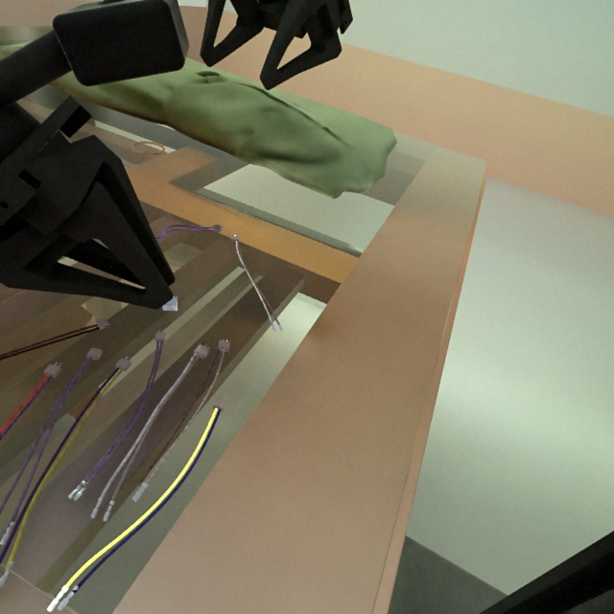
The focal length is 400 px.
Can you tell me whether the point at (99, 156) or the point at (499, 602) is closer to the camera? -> the point at (99, 156)
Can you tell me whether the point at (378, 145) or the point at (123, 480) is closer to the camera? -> the point at (123, 480)
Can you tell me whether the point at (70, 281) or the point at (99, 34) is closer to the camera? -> the point at (99, 34)
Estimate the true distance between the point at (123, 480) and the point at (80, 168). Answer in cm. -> 13.8 centimeters
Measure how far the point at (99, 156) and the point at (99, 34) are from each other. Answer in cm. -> 6.8 centimeters
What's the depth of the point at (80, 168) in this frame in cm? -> 18.3 centimeters
